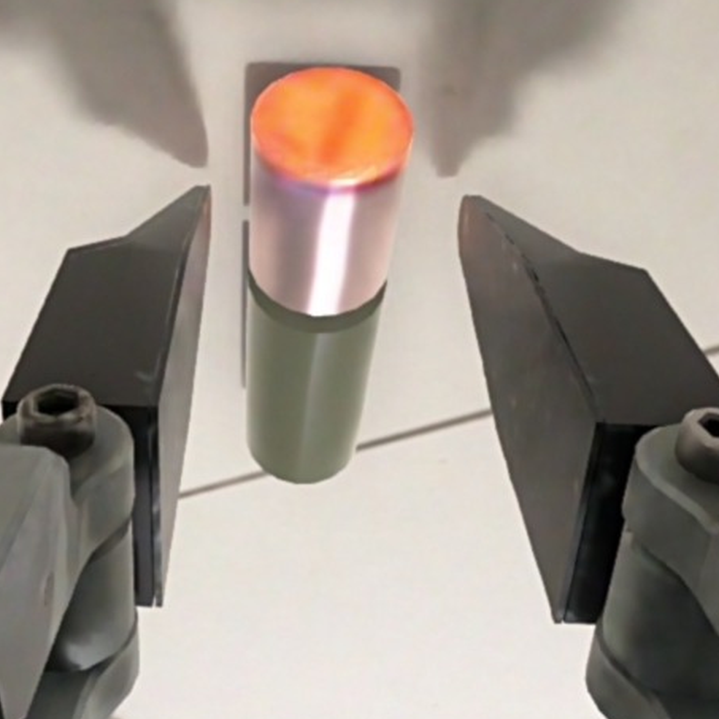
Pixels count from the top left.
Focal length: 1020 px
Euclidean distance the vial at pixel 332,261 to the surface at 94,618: 6 cm
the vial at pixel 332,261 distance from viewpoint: 13 cm
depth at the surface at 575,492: 8 cm
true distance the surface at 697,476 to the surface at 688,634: 1 cm
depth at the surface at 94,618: 7 cm
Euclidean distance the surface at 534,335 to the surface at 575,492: 2 cm
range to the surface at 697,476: 7 cm
